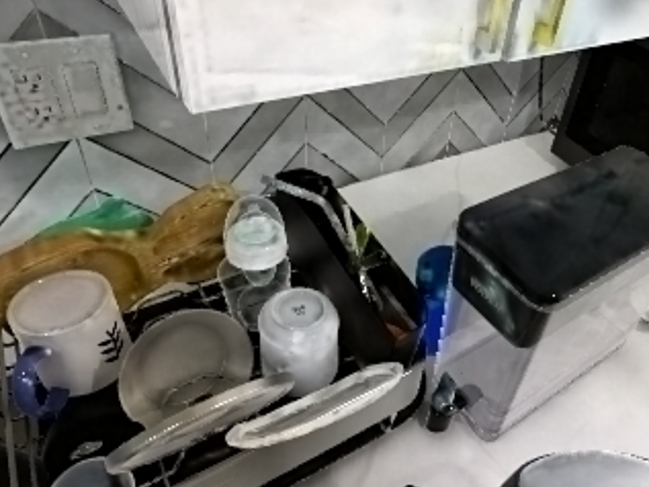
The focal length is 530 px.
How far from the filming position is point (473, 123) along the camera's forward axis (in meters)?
0.997

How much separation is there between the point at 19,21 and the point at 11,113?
0.104m

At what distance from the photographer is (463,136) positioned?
1.006m

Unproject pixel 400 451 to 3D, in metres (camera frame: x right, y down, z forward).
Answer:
(0.090, 0.225, 0.595)

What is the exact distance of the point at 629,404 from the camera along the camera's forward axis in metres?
0.621

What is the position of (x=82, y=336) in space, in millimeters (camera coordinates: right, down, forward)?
(-209, 80, 541)

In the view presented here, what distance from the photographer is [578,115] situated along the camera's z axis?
90.5 centimetres

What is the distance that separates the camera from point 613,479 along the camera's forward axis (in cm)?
19.2

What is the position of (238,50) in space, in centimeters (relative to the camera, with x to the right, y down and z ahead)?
(-5.4, -13.4, 37.3)

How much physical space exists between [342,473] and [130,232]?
330 mm

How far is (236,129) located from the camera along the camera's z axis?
0.792 meters

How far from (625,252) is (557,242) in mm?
64

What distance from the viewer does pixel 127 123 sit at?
71.8 cm

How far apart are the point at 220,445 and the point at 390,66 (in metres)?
0.424

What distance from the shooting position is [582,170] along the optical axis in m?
0.544

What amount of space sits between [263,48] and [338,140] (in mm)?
509

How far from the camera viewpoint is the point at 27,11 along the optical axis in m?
0.604

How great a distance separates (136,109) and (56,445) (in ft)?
1.286
